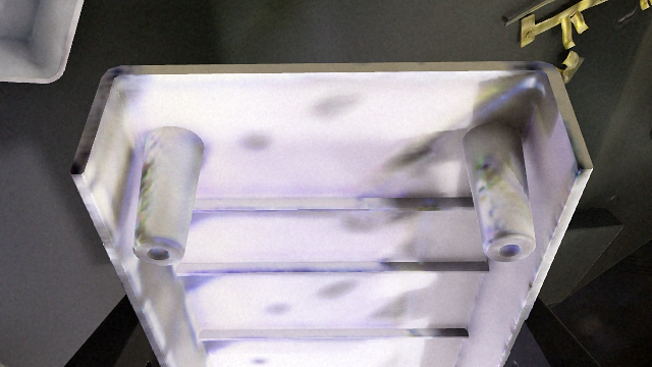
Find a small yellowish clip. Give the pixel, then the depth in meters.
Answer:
[569, 61], 0.345 meters

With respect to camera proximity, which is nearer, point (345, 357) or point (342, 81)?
point (342, 81)

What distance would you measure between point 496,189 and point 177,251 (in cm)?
4.2

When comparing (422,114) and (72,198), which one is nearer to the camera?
(422,114)

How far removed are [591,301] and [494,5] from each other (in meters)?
0.40

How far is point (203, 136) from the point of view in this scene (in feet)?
0.35

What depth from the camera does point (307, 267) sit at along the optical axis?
133 mm

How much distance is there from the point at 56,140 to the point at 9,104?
0.064ft

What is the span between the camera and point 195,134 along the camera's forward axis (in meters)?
0.11

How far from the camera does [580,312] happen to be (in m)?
0.62

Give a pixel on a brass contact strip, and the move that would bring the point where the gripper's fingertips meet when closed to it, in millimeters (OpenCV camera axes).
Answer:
(577, 15), offset (106, -91, 185)

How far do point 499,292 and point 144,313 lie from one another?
58mm

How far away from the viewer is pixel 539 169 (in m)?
0.10

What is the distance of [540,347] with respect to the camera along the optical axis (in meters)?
0.11

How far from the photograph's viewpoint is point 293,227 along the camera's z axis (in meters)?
0.12

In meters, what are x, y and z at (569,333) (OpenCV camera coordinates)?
(0.036, 0.022, 0.113)

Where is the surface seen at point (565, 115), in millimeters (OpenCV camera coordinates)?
(29, -8, 92)

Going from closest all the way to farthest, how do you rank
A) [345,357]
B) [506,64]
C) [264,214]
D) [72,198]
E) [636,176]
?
[506,64]
[264,214]
[345,357]
[72,198]
[636,176]

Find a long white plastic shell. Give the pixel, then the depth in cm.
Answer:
(221,208), 11.8 cm

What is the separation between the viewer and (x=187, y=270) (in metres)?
0.13
